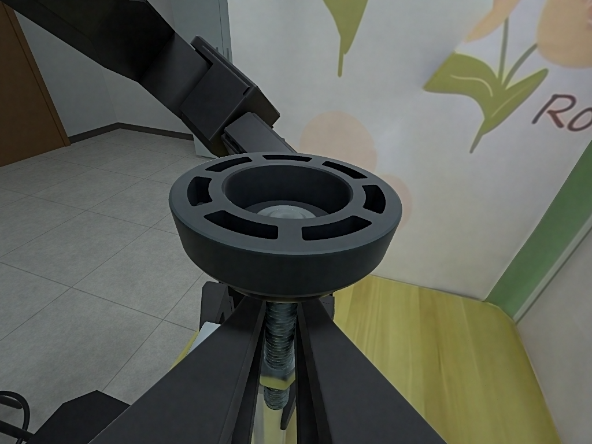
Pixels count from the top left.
### What's the depth of point column 6, row 369 in this frame?
Looks like 1143mm.

### What's the camera depth reading for point column 170, row 86?
Estimated at 382mm.

### Which has more distance from the camera: point column 373, row 204 or point column 263, row 440?
Point column 263, row 440 lies farther out.

